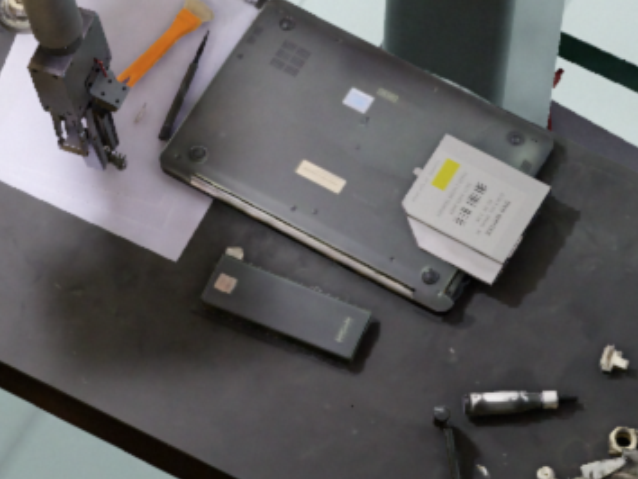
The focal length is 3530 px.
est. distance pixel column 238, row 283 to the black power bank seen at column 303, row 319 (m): 0.08
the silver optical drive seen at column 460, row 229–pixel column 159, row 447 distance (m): 0.38
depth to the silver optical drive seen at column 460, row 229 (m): 3.62
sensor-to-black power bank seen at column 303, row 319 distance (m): 3.58
